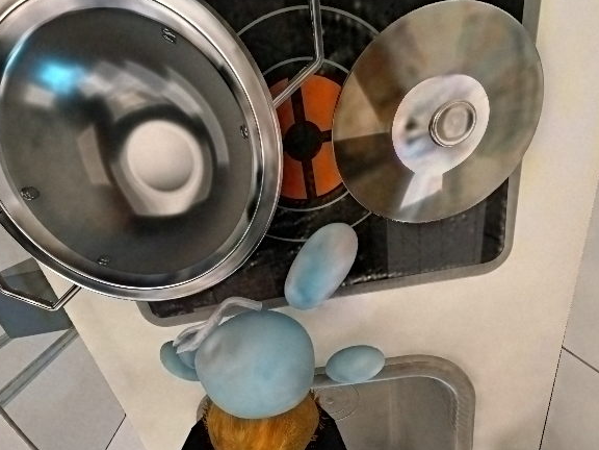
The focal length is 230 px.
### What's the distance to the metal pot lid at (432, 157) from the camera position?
106 millimeters

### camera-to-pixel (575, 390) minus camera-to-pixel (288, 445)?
88 millimeters

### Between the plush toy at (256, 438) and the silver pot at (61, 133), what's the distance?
126 millimeters

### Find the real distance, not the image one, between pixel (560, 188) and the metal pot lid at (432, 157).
69 millimeters

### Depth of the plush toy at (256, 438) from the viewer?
68 millimeters

